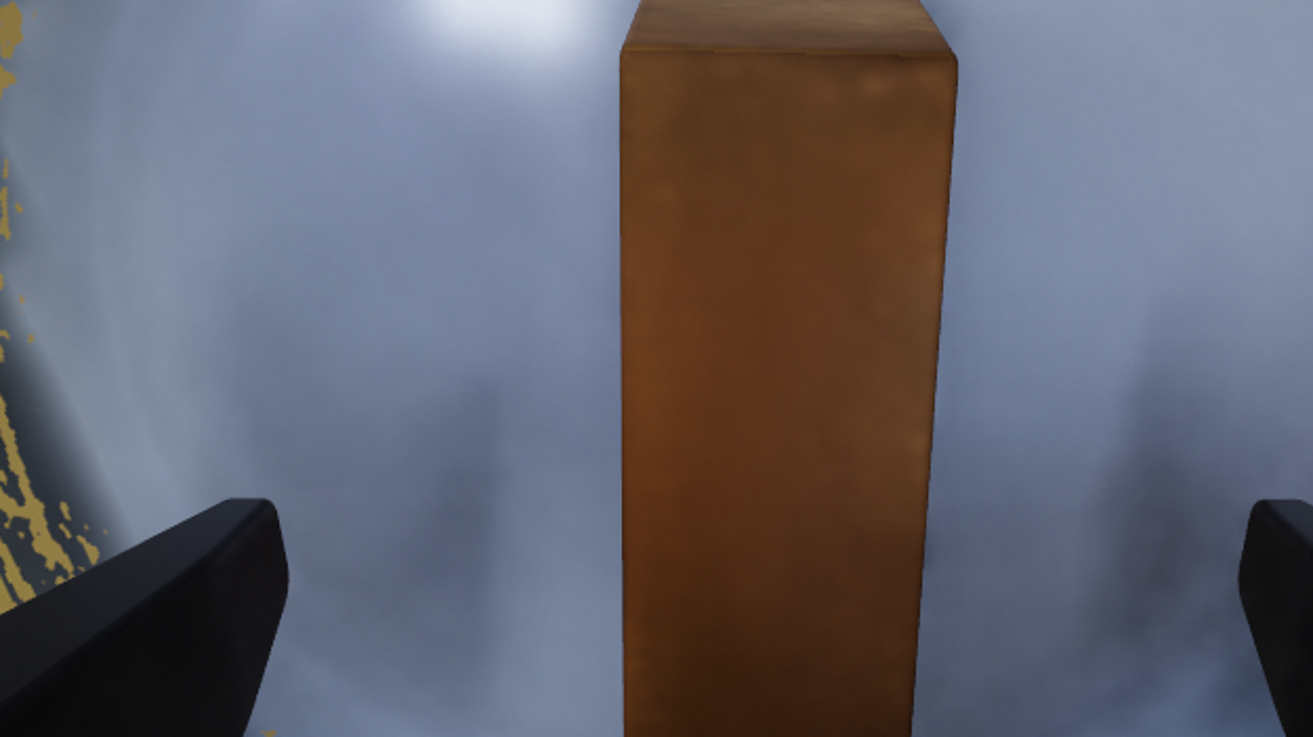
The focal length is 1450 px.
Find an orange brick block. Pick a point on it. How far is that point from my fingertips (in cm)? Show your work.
Where the fingertips would meet: at (763, 529), depth ~ 13.0 cm
Orange brick block: at (822, 528), depth ~ 16.0 cm
Ahead = object depth - fingertip depth = 16.0 - 13.0 = 3.0 cm
Right of the fingertips ~ 0.7 cm
Down from the fingertips ~ 0.6 cm
Straight-line distance = sqrt(ahead**2 + right**2 + down**2) = sqrt(3.0**2 + 0.7**2 + 0.6**2) = 3.1 cm
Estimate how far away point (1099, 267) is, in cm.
20.7
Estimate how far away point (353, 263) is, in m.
0.206
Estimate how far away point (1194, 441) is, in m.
0.216
